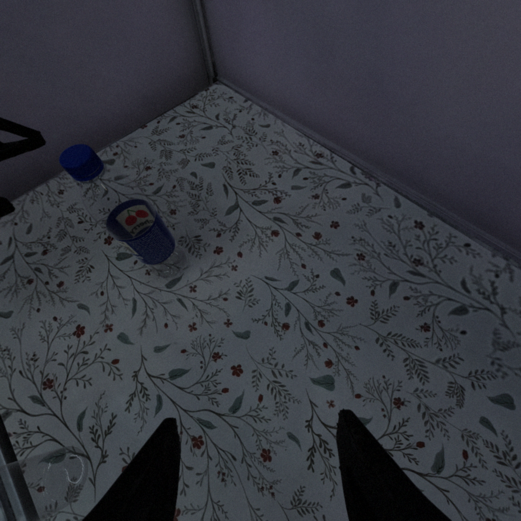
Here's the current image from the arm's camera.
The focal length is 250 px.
Q1. Camera-wise, the clear bottle at (133, 221) or the blue bottle cap at (79, 163), which is closer?
A1. The blue bottle cap.

Q2. Judging by the image, how wide do you think the blue bottle cap at (79, 163) is?
A2. 29 millimeters.

Q3. The clear bottle at (133, 221) width?
A3. 61 millimeters.

